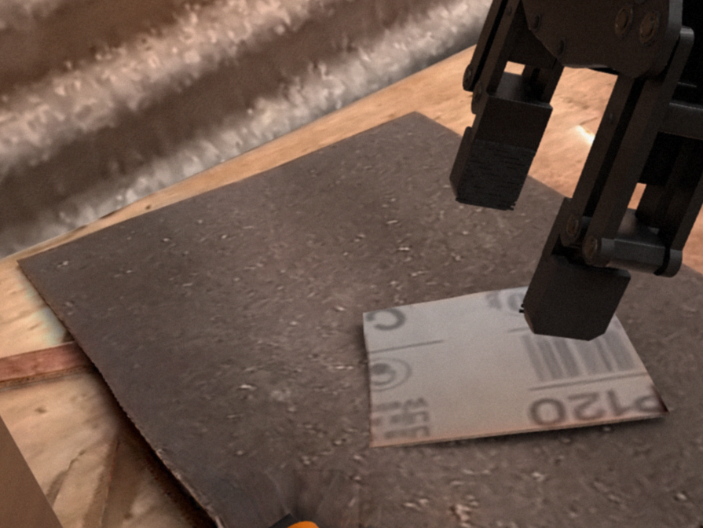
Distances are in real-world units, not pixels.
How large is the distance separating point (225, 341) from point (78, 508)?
0.228 feet

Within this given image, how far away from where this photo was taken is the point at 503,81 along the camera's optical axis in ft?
0.90

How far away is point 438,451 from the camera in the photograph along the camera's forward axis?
27.6cm

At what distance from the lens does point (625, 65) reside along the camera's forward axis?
195mm

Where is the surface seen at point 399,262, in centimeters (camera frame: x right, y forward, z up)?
(1.7, 37.2, 0.1)

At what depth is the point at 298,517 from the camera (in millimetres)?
268

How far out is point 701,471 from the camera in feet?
0.89

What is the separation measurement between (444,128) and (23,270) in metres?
0.18

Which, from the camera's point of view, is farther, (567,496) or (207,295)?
(207,295)

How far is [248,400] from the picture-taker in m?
0.30

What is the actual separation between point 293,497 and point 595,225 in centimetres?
11.0

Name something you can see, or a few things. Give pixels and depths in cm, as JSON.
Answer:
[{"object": "small reddish veneer scrap", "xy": [31, 364], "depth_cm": 34.6}]

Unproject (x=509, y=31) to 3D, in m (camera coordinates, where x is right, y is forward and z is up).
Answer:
(0.039, 0.258, 0.057)

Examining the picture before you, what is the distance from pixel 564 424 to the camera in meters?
0.28

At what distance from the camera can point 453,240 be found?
379 millimetres

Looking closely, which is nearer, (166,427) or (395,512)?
(395,512)

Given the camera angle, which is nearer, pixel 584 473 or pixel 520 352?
pixel 584 473

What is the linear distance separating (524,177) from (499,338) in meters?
0.06
